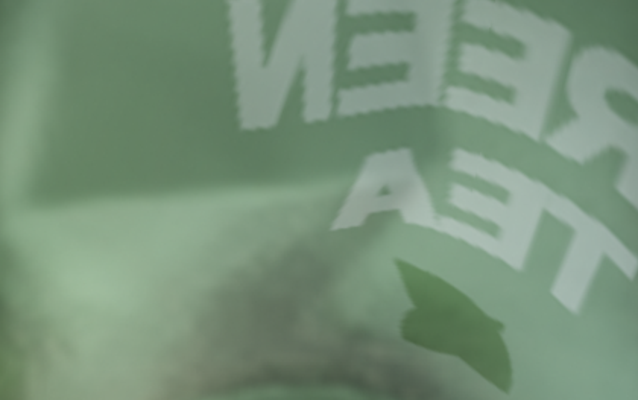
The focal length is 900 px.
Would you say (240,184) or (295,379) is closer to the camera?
(240,184)

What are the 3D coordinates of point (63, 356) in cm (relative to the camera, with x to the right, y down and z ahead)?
(-2.9, 1.8, 10.1)

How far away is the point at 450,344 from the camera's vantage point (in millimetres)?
111

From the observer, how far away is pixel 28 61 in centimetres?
7.2

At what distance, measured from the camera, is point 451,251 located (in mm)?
98

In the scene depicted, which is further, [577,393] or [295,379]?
[295,379]

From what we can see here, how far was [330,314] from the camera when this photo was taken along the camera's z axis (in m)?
0.115

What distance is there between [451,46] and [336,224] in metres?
0.026

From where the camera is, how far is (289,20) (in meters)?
0.075

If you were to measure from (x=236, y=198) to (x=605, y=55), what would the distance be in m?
0.036

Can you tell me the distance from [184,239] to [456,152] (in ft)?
0.097

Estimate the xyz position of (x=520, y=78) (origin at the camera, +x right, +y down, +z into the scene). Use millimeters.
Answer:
(17, -10, 77)

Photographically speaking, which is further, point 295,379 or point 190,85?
point 295,379

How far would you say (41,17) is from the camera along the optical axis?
7.0 cm

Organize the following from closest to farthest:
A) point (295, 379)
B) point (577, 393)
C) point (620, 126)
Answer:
point (620, 126) → point (577, 393) → point (295, 379)

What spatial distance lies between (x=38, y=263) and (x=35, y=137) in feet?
0.055

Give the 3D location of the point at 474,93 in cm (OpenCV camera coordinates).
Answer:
(1.4, -1.0, 8.1)

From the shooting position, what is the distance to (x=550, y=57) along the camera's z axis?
0.074 metres

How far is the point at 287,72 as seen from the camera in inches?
3.08

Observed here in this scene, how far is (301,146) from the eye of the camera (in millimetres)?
84

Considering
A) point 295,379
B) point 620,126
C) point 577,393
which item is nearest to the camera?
point 620,126
